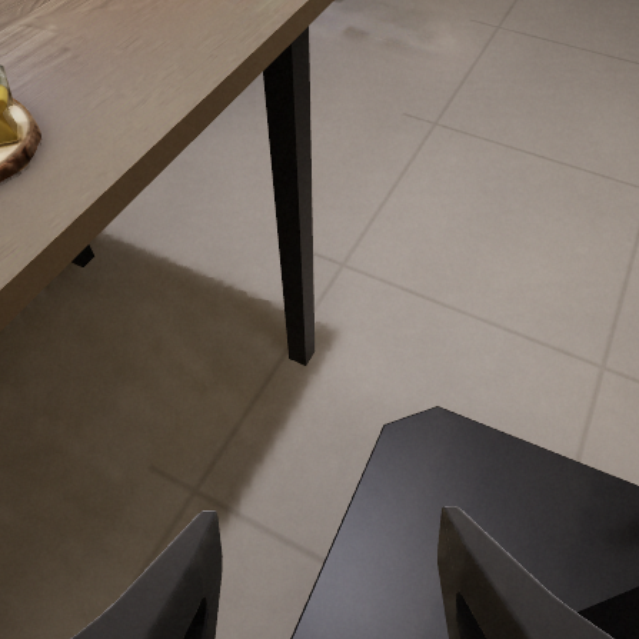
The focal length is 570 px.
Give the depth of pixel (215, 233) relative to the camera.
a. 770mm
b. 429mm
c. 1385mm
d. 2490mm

c

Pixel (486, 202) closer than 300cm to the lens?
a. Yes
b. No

a

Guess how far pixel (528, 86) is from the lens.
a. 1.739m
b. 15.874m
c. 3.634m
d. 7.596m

a

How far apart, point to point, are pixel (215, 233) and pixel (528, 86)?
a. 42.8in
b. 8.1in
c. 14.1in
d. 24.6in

a

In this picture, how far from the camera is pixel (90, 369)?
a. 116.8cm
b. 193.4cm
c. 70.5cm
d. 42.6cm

a

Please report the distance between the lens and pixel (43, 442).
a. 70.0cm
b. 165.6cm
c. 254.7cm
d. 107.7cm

d

